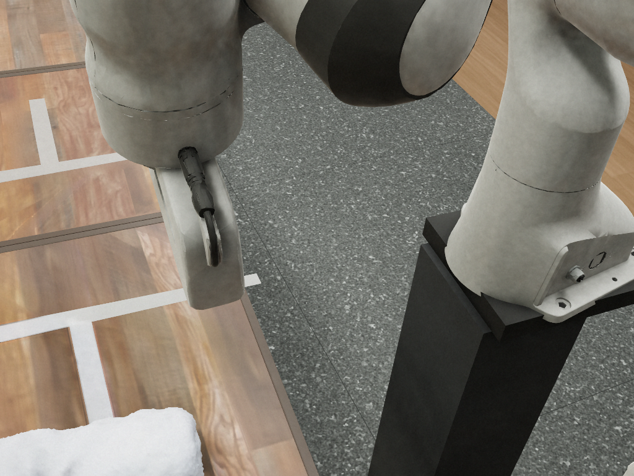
**Which is the more distant of the surface at (529, 141) and the surface at (508, 375)? Reply in plain English.**
Comparing the surface at (529, 141) with the surface at (508, 375), the object at greater depth is the surface at (508, 375).

**Which is the more distant of the surface at (348, 388) and the surface at (15, 387)? Reply in plain English.**
Comparing the surface at (348, 388) with the surface at (15, 387), the object at greater depth is the surface at (348, 388).

**Which is the more distant of the surface at (109, 362) and the surface at (106, 23)? Reply in plain English.**
Comparing the surface at (109, 362) with the surface at (106, 23), the object at greater depth is the surface at (109, 362).

**From this vantage point, how far off is the surface at (86, 202)? Reply in plain English.**
In camera coordinates, the surface at (86, 202) has a depth of 1049 mm.

**Quick check: how far is the surface at (86, 202) from the surface at (348, 388)? Reply in plain English.**
The actual distance between the surface at (86, 202) and the surface at (348, 388) is close to 864 mm.

